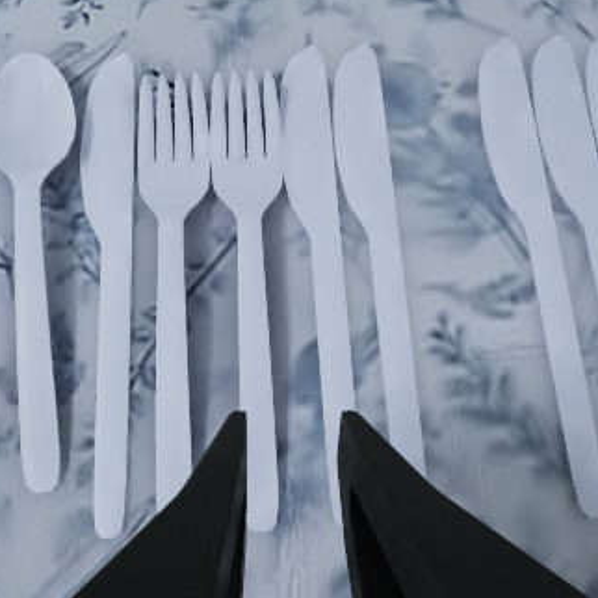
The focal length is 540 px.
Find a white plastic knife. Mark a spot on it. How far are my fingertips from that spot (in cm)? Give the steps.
Where the fingertips would meet: pixel (292, 434), depth ≈ 11.0 cm
White plastic knife: pixel (108, 88), depth ≈ 20.1 cm
Forward = object depth − fingertip depth = 20.1 − 11.0 = 9.1 cm
Right of the fingertips ≈ -6.3 cm
Down from the fingertips ≈ -10.9 cm
Total distance = √(forward² + right² + down²) = √(9.1² + (-6.3)² + (-10.9)²) = 15.5 cm
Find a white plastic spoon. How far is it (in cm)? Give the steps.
Pixel: (34, 145)
Edge pixels: (29, 52), (29, 488)
Size in pixels = 488 − 52 = 436 px
True size ≈ 15.3 cm
Depth = focal length × true size ÷ size in pixels = 540 × 15.3 ÷ 436 = 18.9 cm
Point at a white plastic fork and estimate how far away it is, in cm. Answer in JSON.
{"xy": [249, 197], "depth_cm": 18.5}
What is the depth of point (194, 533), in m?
0.063
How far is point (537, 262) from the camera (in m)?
0.181
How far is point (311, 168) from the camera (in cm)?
19.1
